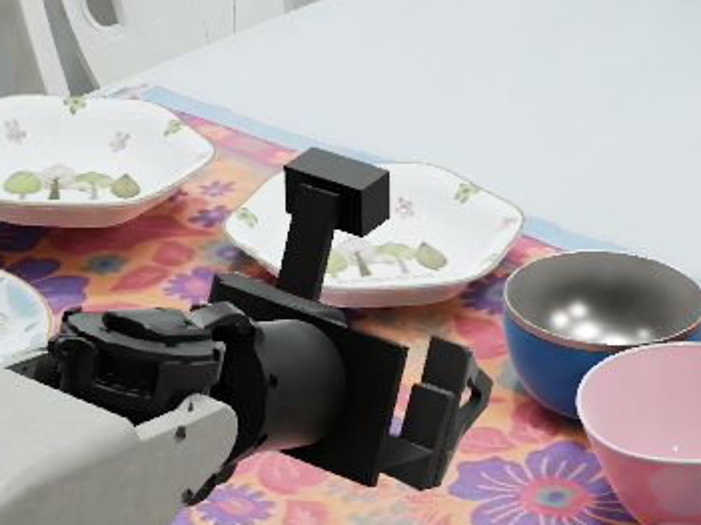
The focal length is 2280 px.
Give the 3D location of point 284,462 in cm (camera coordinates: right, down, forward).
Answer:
(-3.8, 11.6, 132.1)

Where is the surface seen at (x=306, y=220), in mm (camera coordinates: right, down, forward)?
(-19, -18, 1002)

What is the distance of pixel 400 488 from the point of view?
1.30 m

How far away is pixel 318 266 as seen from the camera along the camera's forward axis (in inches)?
39.34

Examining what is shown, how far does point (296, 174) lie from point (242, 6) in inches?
42.33

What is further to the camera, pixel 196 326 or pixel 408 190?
pixel 408 190

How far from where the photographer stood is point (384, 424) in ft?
3.28

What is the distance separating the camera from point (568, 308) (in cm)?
142.4

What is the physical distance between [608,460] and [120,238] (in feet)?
1.55

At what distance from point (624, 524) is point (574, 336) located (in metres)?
0.19

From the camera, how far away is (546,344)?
1.33m

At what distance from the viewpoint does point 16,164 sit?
1598 mm

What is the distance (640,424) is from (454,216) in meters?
0.31

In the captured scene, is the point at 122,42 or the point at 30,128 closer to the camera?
the point at 30,128

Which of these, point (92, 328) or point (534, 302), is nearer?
point (92, 328)

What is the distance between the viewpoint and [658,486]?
1.21 metres

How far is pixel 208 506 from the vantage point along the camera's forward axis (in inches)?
50.29
